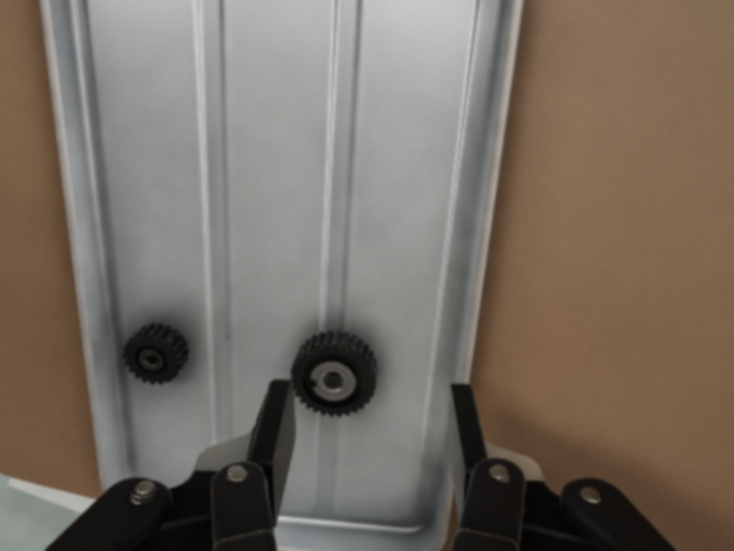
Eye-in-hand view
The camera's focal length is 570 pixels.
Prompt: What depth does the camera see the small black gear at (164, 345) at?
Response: Estimated at 21 centimeters.

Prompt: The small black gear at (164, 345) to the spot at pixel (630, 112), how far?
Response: About 18 centimeters apart.

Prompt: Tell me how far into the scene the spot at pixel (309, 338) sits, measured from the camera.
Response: 22 centimeters.

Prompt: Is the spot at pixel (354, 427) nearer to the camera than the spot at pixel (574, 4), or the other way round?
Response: That would be the spot at pixel (574, 4).

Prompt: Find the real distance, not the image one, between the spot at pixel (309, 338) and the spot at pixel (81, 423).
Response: That's roughly 11 centimeters.

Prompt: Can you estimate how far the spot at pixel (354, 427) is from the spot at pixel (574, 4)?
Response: Roughly 17 centimeters in a straight line.

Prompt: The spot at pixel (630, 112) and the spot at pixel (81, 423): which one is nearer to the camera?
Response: I'd say the spot at pixel (630, 112).

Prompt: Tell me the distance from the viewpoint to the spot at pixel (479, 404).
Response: 23 centimeters, roughly.

